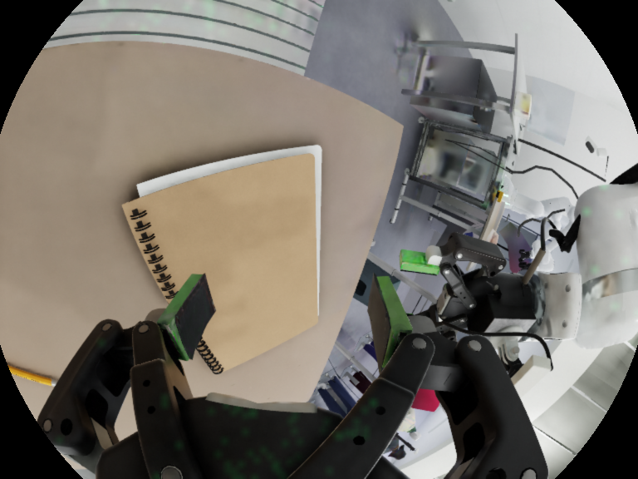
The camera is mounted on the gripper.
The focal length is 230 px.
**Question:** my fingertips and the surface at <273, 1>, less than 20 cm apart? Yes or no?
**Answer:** No

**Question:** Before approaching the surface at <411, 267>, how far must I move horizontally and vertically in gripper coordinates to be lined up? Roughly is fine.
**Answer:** Move the gripper 10 cm right and 3 cm down.

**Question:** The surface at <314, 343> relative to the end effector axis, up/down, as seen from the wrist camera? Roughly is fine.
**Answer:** Target offset 22 cm down.

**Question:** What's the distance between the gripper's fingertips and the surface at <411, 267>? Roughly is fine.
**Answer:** It measures 12 cm.

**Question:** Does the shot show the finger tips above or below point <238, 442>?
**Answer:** In the shot, the finger tips are above point <238, 442>.

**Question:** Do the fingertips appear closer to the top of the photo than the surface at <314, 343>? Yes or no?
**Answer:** Yes.

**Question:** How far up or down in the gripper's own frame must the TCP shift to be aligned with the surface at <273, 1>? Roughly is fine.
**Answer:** The TCP, moving up or down in the tool frame to center on the surface at <273, 1>, needs to go 28 cm up.

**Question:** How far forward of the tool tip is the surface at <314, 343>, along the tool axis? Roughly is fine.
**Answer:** Looks like 14 cm.

